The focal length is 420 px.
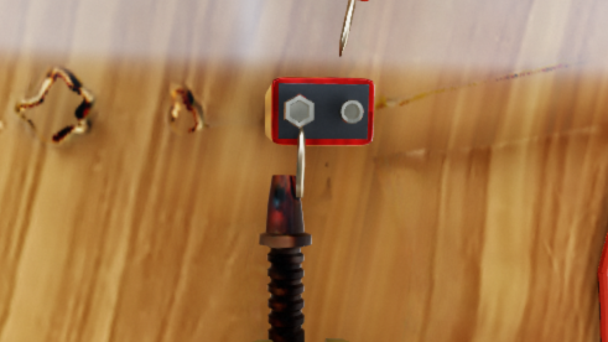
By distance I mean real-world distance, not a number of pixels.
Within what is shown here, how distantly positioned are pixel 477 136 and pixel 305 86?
0.271 ft

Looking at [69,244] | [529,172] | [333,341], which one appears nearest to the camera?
[333,341]

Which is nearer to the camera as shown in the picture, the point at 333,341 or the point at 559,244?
the point at 333,341

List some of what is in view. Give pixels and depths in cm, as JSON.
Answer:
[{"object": "black probe", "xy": [286, 190], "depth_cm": 9.5}]

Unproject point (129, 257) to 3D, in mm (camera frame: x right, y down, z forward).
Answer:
(-58, 29, 136)

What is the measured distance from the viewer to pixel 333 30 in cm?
14.5

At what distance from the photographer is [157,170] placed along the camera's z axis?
0.451 feet

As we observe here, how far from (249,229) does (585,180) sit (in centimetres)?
12.1

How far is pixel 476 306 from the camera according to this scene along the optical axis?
0.497ft

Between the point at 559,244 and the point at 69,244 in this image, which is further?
the point at 559,244

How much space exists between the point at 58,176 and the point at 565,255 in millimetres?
178

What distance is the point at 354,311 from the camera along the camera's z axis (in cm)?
14.6

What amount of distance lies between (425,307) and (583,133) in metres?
0.085

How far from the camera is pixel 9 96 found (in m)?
0.131

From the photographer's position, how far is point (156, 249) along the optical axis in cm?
13.7

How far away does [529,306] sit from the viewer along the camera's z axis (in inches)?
6.05

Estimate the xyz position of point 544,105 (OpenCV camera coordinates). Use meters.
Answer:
(0.086, -0.023, 0.155)

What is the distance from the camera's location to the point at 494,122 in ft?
0.501
